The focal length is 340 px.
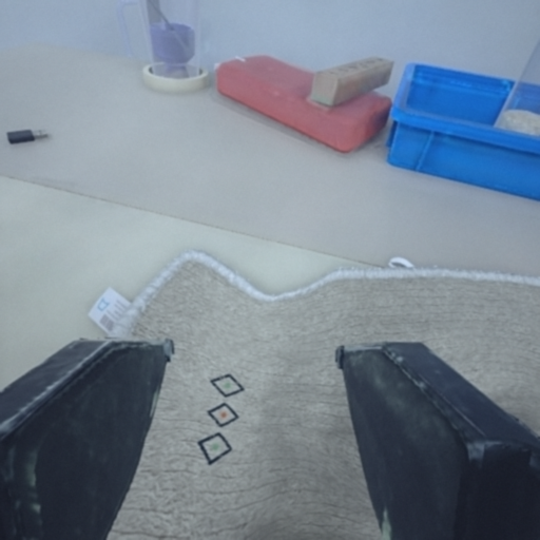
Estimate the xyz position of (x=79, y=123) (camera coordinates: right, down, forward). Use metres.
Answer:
(-0.224, -0.172, 0.398)

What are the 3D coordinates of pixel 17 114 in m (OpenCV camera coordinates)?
(-0.300, -0.185, 0.402)

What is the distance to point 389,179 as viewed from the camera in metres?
0.364

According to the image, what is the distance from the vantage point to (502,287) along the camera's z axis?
24.8 cm

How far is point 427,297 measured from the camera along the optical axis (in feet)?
0.741

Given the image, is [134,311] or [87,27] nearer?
[134,311]

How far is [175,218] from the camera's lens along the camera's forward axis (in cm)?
28.4

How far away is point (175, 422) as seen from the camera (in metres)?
0.162

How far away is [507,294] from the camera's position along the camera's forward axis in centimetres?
24.2

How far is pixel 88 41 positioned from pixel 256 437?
100.7 centimetres

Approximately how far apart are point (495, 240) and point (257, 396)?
258 mm

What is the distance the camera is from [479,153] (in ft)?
1.145

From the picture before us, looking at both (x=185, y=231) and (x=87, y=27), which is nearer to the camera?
(x=185, y=231)

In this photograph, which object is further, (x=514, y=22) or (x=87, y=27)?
(x=87, y=27)

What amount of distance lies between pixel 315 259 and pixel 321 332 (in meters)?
0.077

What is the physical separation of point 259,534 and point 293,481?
23 mm

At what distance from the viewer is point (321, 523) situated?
127 mm

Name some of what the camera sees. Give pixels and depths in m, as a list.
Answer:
- clear plastic jug (174, 38): 0.463 m
- red flat block (253, 84): 0.448 m
- blue plastic bin (451, 123): 0.331 m
- tan wooden block (372, 73): 0.426 m
- small black usb stick (25, 134): 0.353 m
